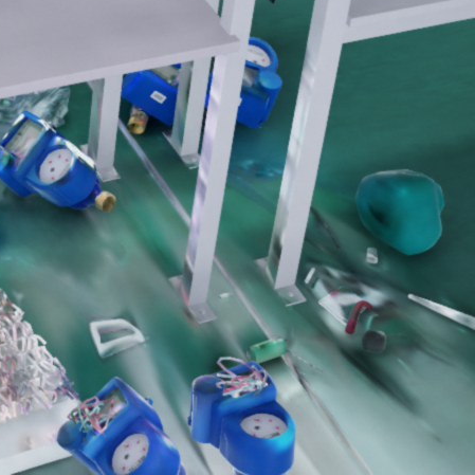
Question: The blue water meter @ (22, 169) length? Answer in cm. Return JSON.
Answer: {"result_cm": 17}

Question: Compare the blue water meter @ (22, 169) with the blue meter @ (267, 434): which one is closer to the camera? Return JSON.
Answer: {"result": "blue meter"}

